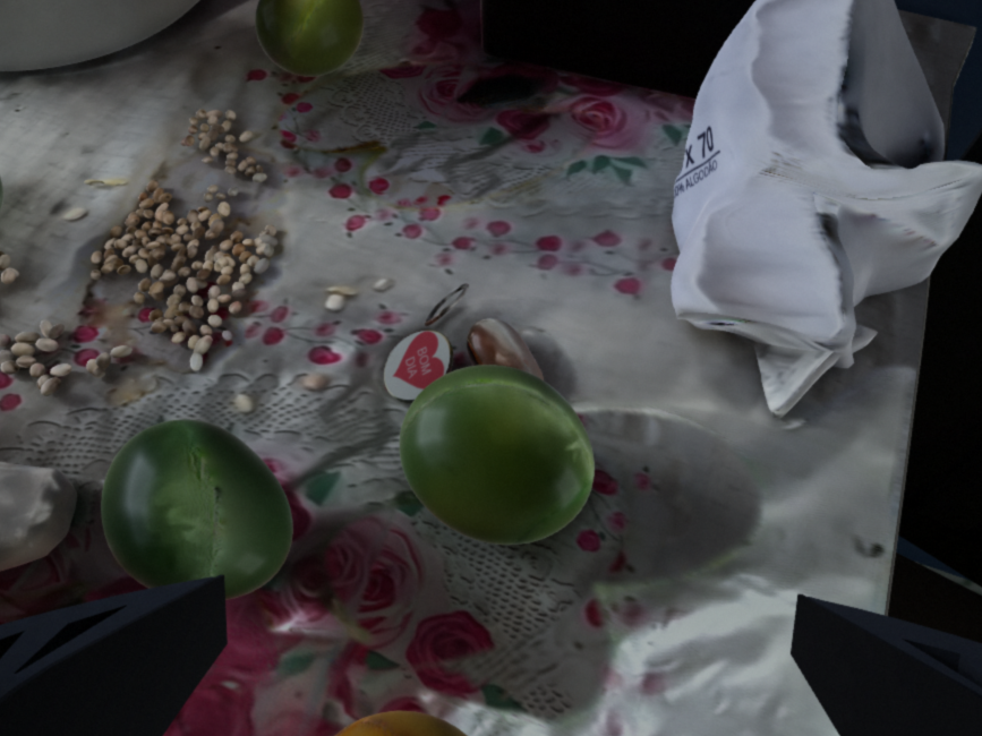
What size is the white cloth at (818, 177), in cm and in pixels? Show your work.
True size: about 16.3 cm
Endpoints: (710, 66), (920, 281)
Size in the image = sqrt((920 - 710)^2 + (281 - 66)^2) = 301 px
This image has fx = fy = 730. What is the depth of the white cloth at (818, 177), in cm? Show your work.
Depth = focal length * true size / size in the image = 730 * 16.3 / 301 = 39.5 cm
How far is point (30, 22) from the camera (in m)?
0.434
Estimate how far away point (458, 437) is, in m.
0.285
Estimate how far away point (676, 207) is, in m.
0.401
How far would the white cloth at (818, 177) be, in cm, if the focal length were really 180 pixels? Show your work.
Depth = focal length * true size / size in the image = 180 * 16.3 / 301 = 9.7 cm
